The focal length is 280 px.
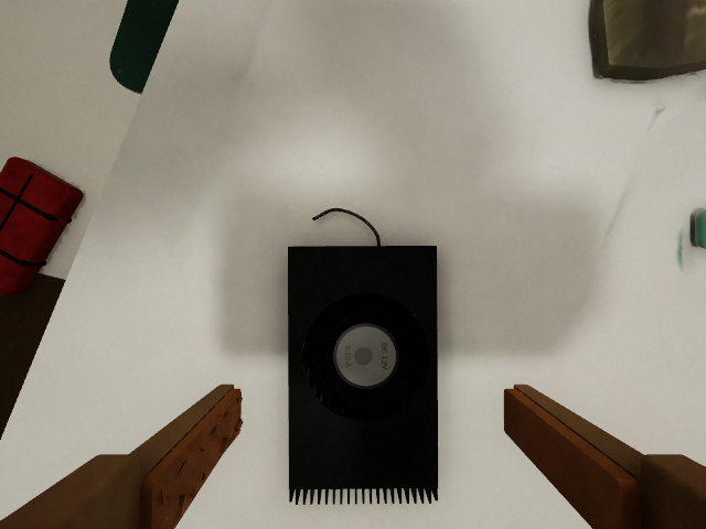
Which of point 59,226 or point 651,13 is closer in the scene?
point 651,13

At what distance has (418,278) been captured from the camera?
10.4 centimetres

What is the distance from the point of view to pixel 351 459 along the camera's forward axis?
104 millimetres

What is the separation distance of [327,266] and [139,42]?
3.042ft

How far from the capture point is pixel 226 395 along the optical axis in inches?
2.91

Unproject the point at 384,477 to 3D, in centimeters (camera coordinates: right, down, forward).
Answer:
(1.2, 7.8, 10.4)

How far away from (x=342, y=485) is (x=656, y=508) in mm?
91

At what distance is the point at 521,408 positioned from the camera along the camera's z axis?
7.0cm

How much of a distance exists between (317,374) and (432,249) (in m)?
0.07

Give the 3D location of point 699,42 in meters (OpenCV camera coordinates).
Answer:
(0.136, -0.087, 0.111)

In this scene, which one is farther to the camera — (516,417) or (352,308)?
(352,308)

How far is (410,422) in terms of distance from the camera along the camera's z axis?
0.10 meters

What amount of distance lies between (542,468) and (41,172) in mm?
1307

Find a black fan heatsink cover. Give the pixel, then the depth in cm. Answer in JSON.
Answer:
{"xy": [343, 442], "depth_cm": 10.4}

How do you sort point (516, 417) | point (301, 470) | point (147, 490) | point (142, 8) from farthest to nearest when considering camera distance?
point (142, 8) > point (301, 470) > point (516, 417) > point (147, 490)

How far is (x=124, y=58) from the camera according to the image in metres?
0.68

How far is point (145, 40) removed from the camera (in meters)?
0.68

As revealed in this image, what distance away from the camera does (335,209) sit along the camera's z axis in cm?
11.8
